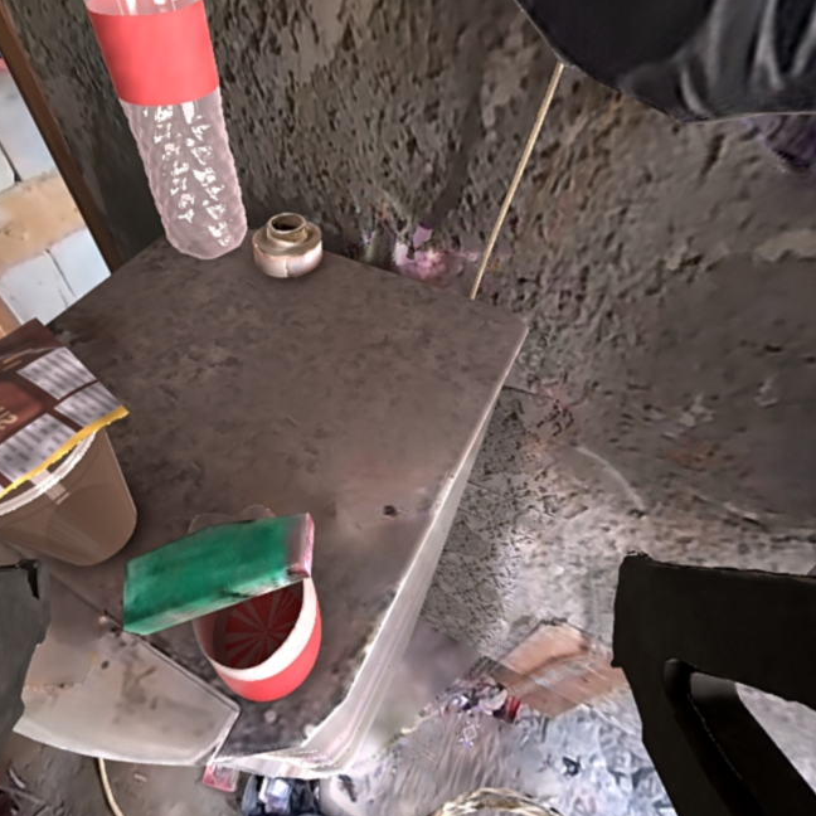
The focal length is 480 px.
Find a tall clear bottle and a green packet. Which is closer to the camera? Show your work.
Tall clear bottle: pixel (187, 176), depth ≈ 32.8 cm
Green packet: pixel (221, 568), depth ≈ 13.4 cm
Depths: 13.4 < 32.8
Answer: green packet
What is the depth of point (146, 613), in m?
0.127
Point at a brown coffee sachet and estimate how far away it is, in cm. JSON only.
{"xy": [15, 391], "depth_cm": 18.1}
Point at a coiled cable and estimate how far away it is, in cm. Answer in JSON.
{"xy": [532, 810], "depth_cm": 96.7}
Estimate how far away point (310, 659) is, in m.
0.192
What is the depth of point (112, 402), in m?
0.182
